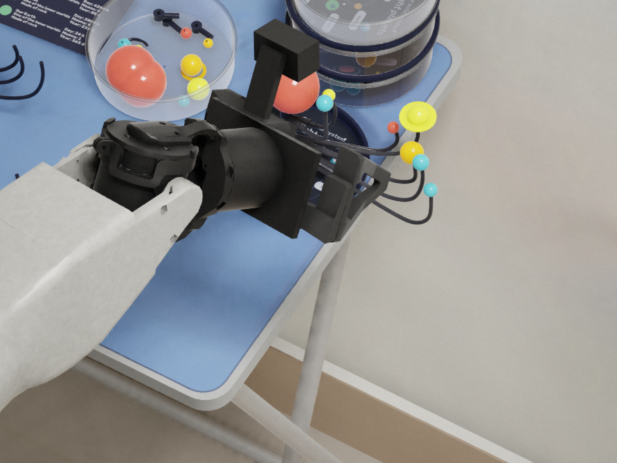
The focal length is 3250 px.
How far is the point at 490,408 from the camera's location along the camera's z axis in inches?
123.38

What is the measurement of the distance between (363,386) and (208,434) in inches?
7.59

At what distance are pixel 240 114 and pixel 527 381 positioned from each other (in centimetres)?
83.2

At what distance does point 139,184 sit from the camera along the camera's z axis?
7.107ft

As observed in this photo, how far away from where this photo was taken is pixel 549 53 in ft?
8.666

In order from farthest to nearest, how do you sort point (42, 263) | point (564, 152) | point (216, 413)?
point (216, 413) → point (564, 152) → point (42, 263)

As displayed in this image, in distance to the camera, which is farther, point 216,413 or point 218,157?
point 216,413

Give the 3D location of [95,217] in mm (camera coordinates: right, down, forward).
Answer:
(-140, -10, 2132)

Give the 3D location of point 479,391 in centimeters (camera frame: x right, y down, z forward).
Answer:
(16.5, 15.4, 312.1)

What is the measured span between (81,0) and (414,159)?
37.9 cm

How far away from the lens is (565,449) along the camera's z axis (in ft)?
10.216

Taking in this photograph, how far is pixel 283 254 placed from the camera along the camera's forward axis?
8.373 ft

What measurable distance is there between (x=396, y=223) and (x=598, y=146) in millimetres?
321

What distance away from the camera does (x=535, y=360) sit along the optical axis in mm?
3020

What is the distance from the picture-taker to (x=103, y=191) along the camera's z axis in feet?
7.167

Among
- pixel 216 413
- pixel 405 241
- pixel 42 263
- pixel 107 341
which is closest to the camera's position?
pixel 42 263

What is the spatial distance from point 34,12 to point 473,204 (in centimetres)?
44.3

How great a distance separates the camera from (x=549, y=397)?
305.6cm

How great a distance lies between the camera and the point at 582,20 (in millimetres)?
2584

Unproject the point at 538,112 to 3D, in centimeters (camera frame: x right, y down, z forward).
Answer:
(19.2, -10.0, 271.3)

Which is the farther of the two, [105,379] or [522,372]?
[105,379]

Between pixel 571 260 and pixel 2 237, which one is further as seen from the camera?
pixel 571 260

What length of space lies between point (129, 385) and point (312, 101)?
904mm
